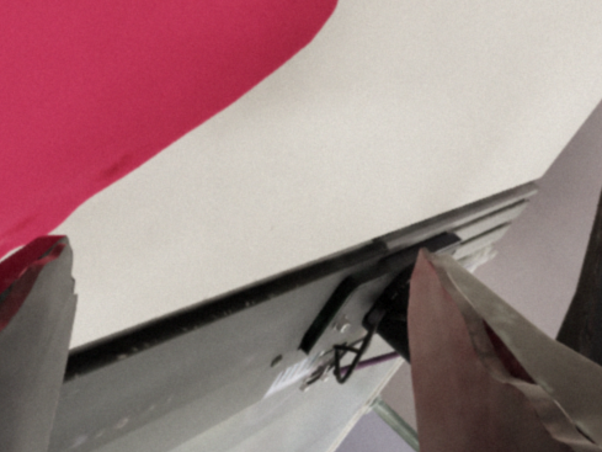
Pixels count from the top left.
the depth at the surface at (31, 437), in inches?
Roughly 4.9 inches
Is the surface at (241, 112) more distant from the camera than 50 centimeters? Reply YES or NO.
NO
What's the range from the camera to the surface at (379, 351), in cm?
Roughly 92.9 centimeters
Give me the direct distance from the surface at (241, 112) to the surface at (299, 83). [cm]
Roughly 3.3 centimeters
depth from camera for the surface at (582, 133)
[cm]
Roughly 96.2 centimeters
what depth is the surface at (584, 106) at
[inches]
Roughly 33.4 inches
